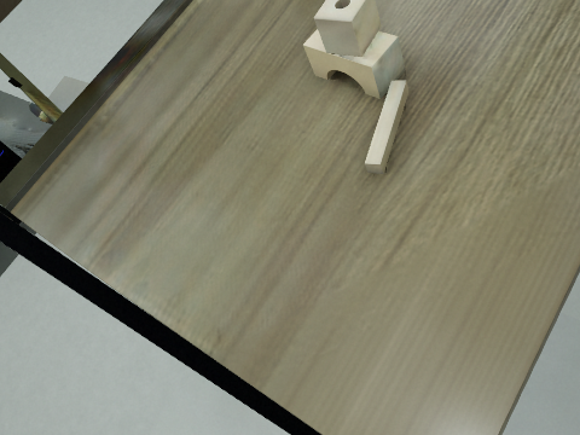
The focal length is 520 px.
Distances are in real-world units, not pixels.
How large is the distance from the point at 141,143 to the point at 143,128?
0.055 feet

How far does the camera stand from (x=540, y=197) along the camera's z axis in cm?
28.7

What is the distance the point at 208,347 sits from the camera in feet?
1.005

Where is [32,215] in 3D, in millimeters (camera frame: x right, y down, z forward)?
(-217, -2, 428)

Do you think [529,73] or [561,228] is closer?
[561,228]

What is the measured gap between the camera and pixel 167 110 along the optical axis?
0.439 meters

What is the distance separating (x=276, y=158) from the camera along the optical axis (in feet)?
1.204

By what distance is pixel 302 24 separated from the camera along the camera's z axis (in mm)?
437

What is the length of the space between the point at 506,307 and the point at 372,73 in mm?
169

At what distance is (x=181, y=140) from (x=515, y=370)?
285 millimetres

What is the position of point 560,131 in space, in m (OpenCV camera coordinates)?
(0.153, -0.049, 0.304)

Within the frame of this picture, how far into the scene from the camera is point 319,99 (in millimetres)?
383

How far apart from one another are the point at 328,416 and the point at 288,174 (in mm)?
160

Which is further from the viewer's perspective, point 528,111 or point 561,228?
point 528,111

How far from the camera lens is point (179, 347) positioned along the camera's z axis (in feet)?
1.612

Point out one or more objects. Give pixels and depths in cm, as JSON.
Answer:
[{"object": "light wooden block", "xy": [380, 59], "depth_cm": 34.2}]

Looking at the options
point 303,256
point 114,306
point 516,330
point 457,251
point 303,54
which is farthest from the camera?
point 114,306

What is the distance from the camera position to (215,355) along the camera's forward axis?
30.2 cm
